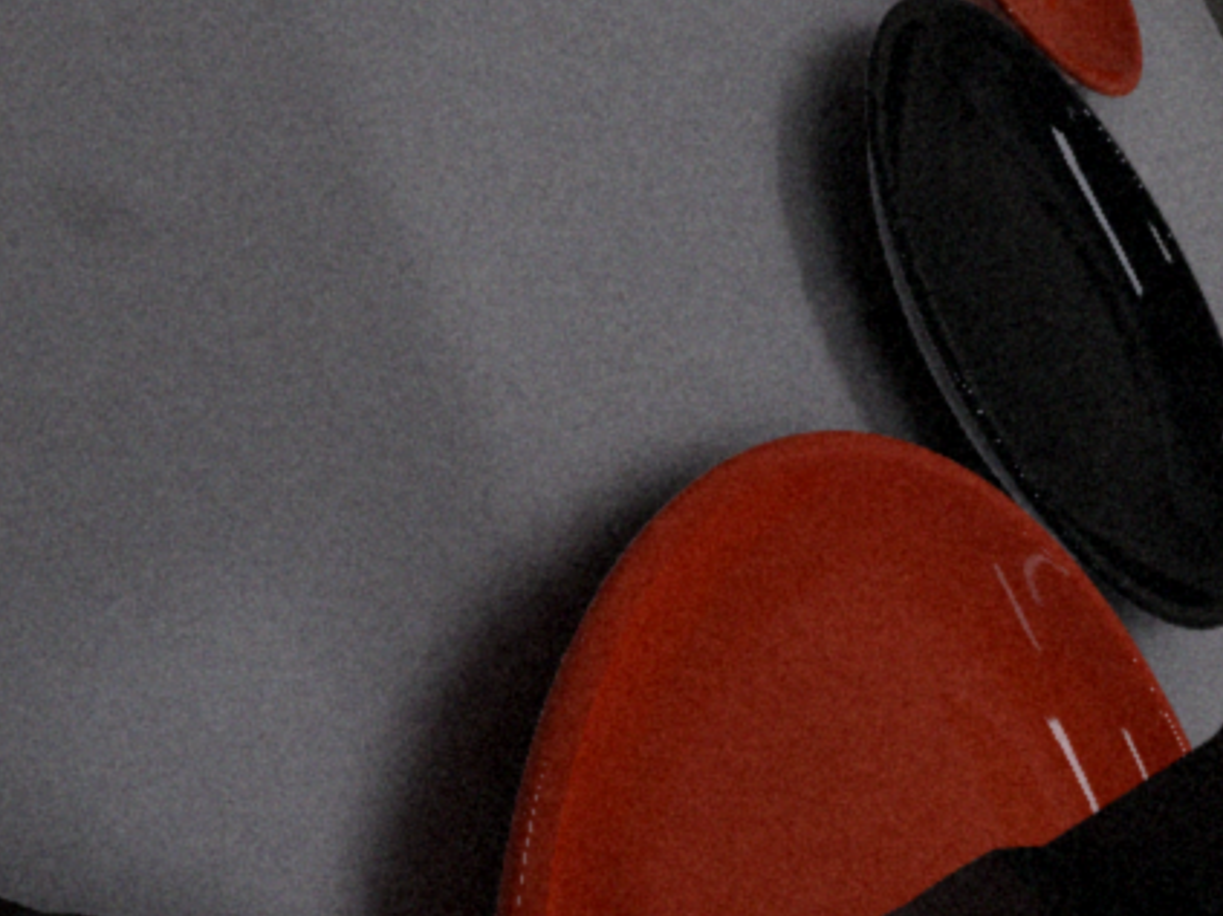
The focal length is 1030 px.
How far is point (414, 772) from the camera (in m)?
0.10
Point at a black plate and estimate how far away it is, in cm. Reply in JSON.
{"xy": [1146, 379], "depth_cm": 26.3}
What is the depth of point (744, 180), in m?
0.18
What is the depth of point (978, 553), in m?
0.17
